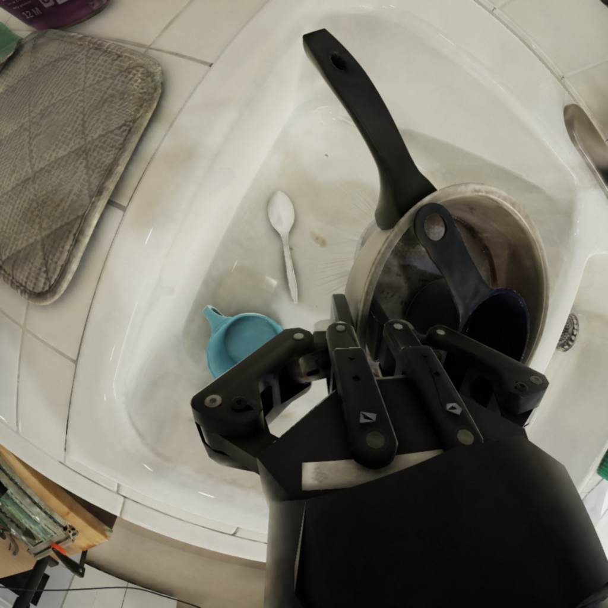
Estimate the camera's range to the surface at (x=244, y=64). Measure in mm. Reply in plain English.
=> The photo places the surface at (x=244, y=64) at a depth of 149 millimeters.
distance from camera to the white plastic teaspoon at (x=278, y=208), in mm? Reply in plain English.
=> The white plastic teaspoon at (x=278, y=208) lies at roughly 354 millimeters from the camera.
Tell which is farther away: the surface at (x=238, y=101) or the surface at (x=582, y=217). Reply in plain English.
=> When the surface at (x=238, y=101) and the surface at (x=582, y=217) are compared by camera distance, the farther is the surface at (x=582, y=217).
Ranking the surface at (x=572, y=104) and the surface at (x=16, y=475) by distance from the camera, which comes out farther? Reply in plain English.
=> Of the two, the surface at (x=572, y=104) and the surface at (x=16, y=475), the farther is the surface at (x=16, y=475).
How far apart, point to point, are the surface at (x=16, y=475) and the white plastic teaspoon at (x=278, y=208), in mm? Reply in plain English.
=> The distance from the surface at (x=16, y=475) to the white plastic teaspoon at (x=278, y=208) is 716 millimeters.
